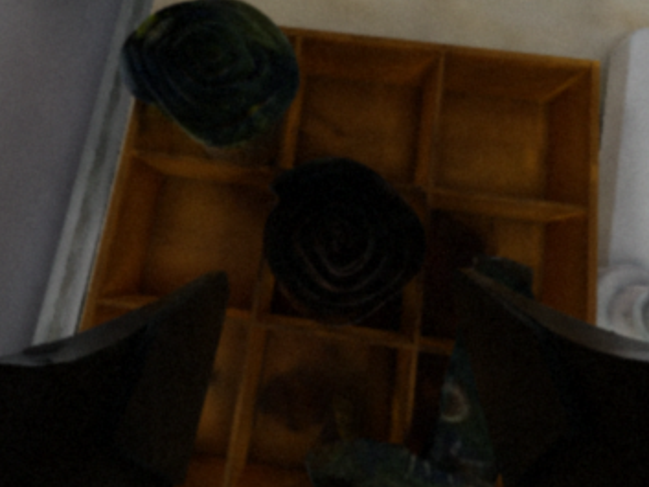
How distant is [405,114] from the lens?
25.8 cm

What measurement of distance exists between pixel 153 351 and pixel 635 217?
0.881 ft

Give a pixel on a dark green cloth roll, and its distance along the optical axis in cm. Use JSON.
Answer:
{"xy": [181, 52], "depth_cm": 19.2}

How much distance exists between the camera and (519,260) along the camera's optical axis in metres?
0.25

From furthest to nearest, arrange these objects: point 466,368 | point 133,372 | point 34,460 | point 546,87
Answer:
point 546,87, point 466,368, point 133,372, point 34,460

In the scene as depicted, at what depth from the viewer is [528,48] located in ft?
0.87

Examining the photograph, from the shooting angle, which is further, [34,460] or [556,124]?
[556,124]

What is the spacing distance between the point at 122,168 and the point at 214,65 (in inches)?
3.08

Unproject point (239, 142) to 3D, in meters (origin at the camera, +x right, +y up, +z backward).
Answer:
(-0.045, 0.056, -0.203)

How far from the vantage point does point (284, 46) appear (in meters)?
0.19

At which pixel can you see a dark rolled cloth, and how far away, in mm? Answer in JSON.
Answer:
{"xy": [309, 232], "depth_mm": 187}

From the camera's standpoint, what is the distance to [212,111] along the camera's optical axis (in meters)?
0.19

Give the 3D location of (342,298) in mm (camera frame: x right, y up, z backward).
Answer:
(8, -23, -183)

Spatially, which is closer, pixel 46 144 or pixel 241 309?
pixel 241 309

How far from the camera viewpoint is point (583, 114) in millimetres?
217

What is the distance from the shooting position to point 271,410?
0.806 ft

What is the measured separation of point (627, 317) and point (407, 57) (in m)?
0.19

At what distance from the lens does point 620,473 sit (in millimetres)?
70

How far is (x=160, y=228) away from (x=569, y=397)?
9.40 inches
